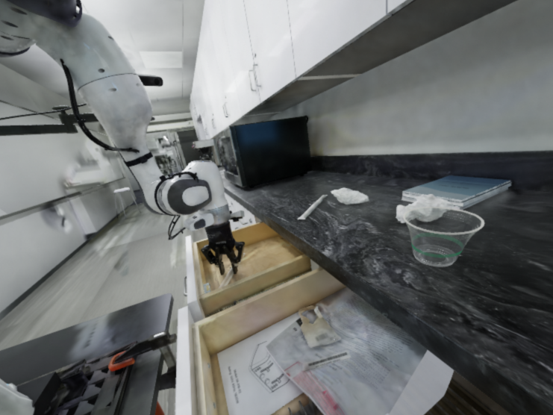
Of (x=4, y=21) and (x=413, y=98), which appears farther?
(x=413, y=98)

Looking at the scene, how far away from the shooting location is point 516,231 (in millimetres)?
384

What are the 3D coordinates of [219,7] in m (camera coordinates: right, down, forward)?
(-0.392, -1.341, 1.400)

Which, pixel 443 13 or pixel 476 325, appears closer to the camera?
pixel 476 325

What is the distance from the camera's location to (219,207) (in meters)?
0.58

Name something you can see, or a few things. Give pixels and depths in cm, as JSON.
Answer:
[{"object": "clear plastic cup", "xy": [450, 229], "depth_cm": 34.6}, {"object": "paper sheet", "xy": [254, 371], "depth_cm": 36.5}, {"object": "black microwave", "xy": [280, 148], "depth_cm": 118.4}, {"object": "blue book", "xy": [466, 187], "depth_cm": 57.1}]

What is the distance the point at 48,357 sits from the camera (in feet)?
1.39

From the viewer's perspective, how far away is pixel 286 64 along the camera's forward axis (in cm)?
86.0

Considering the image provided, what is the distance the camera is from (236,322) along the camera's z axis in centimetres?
41.7

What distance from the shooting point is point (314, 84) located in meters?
0.98

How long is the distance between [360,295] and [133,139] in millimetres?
570

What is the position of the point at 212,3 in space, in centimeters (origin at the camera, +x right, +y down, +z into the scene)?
(-46.8, -146.8, 149.9)

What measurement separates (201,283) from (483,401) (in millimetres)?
523

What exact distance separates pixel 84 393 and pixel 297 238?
46.1 centimetres

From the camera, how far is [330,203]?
28.04 inches

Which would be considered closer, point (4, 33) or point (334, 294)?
point (4, 33)

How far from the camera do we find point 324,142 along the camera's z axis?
50.79 inches

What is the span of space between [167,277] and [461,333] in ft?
7.62
